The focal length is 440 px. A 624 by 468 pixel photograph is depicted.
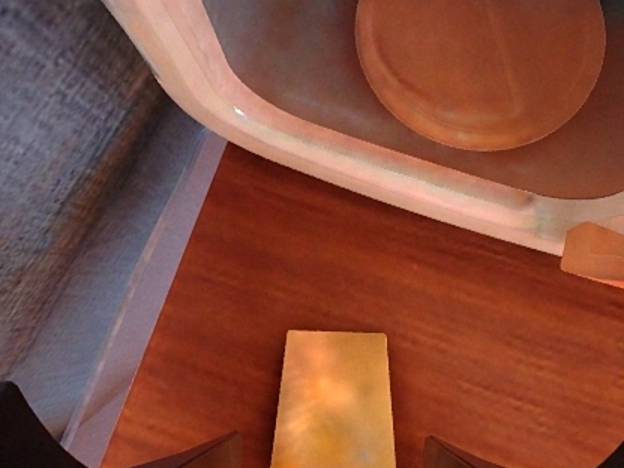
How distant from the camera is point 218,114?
0.145 meters

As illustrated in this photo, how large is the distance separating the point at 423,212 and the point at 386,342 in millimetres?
50

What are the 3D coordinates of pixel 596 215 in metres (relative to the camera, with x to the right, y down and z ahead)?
(0.084, -0.006, 0.127)

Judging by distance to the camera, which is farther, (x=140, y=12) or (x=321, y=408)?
(x=321, y=408)

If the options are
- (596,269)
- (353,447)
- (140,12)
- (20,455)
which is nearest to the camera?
(20,455)

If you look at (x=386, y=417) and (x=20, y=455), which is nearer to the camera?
(x=20, y=455)

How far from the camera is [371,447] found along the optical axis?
0.139 meters

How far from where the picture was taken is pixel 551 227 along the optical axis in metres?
0.141

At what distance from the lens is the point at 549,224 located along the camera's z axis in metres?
0.140

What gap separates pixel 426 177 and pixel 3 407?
122 millimetres

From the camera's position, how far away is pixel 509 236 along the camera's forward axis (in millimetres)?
158

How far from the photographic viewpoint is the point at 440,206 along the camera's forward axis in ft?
0.493

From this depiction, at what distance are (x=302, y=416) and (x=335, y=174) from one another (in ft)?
0.268

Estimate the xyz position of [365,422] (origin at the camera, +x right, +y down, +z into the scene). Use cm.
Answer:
(1.7, 6.0, 14.4)

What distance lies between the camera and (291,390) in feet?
0.499

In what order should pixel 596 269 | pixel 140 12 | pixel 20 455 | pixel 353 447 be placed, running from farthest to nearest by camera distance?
1. pixel 353 447
2. pixel 596 269
3. pixel 140 12
4. pixel 20 455

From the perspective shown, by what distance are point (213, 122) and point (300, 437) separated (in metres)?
0.107

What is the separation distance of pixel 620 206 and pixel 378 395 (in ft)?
0.307

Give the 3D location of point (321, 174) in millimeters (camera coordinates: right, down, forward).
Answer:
(4, -22, 164)

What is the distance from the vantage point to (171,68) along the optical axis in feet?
0.397

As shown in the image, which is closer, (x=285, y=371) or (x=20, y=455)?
(x=20, y=455)

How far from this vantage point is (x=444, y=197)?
0.146 metres

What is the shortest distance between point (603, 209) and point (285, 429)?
0.117 meters
